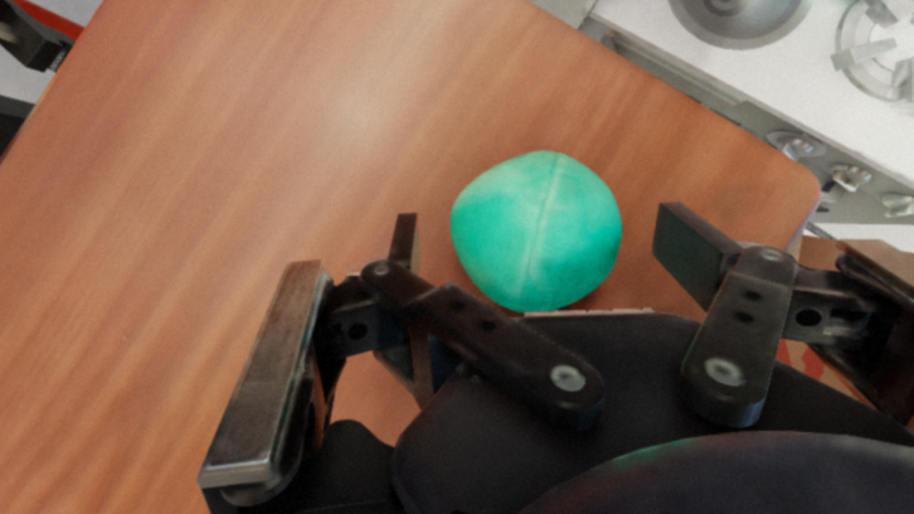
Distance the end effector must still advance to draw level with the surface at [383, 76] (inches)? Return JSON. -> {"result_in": 2}
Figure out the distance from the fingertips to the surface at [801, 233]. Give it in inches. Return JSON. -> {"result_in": 5}
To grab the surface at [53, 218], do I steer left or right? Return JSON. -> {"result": "left"}
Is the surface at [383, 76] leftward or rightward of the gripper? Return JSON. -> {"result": "left"}
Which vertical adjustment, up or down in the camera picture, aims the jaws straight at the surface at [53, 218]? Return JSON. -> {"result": "down"}
